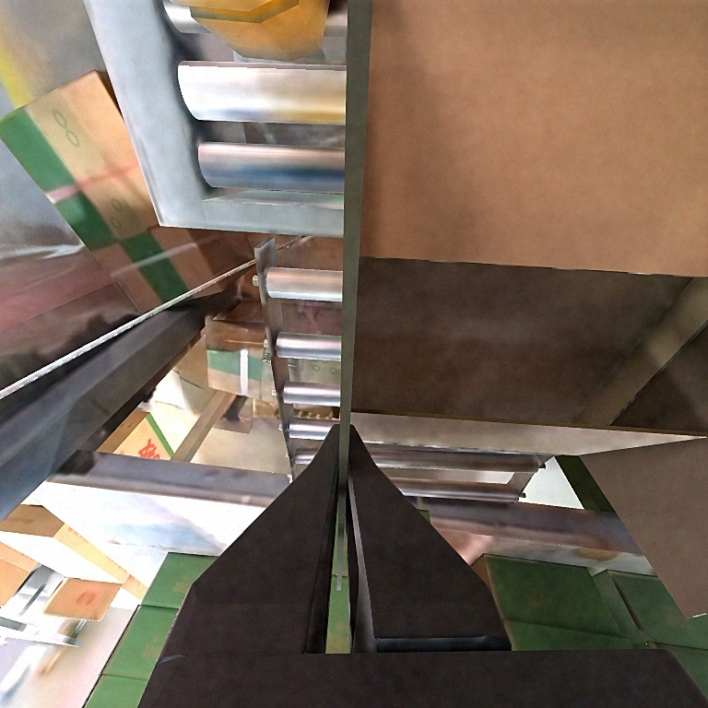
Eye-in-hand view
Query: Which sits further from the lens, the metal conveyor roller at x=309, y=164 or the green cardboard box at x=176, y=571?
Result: the green cardboard box
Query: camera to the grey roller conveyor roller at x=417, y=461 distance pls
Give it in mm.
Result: 401 millimeters
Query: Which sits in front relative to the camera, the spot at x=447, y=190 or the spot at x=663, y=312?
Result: the spot at x=447, y=190
